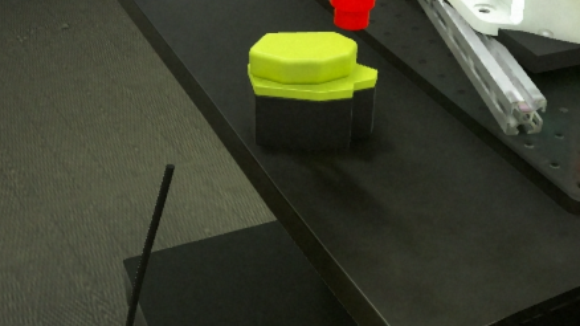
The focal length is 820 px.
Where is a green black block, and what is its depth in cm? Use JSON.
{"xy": [285, 70], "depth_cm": 49.0}
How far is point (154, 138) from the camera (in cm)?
186.4
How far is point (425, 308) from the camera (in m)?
0.413
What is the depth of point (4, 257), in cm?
150.5
